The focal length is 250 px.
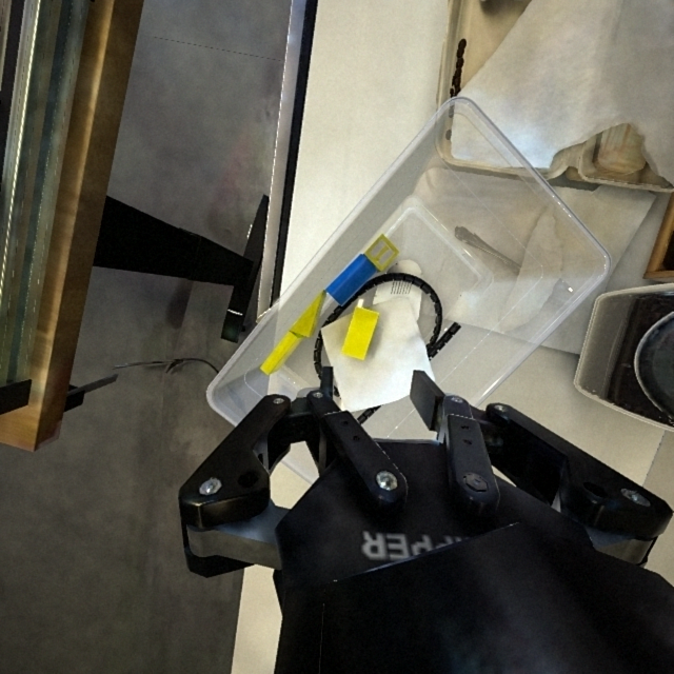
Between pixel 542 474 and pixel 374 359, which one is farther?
pixel 374 359

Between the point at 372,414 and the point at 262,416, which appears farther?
the point at 372,414

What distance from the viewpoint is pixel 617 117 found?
24.3 cm

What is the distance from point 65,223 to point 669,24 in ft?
2.210

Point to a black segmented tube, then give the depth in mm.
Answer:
[418,281], 300 mm

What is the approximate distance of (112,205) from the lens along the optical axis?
36.1 cm

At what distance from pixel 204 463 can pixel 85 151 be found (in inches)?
15.62

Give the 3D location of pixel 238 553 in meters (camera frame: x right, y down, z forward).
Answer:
(-0.026, 0.058, 0.066)

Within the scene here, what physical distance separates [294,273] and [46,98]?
0.951 feet

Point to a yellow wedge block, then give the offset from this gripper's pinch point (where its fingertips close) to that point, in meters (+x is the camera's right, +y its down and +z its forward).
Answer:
(312, 312), offset (-0.053, -0.058, 0.118)

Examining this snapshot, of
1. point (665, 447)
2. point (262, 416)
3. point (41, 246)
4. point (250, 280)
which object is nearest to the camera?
point (262, 416)

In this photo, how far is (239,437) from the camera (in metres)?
0.087

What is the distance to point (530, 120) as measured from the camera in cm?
25.9

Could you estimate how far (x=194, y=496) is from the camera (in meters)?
0.064

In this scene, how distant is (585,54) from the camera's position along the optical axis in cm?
24.4

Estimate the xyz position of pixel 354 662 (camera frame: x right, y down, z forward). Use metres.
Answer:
(0.002, 0.041, 0.031)

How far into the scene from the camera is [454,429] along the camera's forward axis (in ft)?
0.302

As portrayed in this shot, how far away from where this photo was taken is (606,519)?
70mm

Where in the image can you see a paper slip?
(385,293)

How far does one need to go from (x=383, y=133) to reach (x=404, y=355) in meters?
0.269
